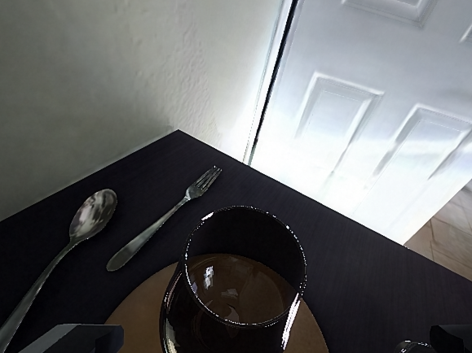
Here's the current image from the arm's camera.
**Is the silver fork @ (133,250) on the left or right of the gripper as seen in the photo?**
Left for the silver fork @ (133,250).

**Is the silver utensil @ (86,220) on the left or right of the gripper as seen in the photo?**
Left for the silver utensil @ (86,220).

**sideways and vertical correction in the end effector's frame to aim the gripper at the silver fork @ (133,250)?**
Move the gripper 12.8 cm left and 2.5 cm down.

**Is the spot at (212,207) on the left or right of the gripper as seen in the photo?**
Left for the spot at (212,207).

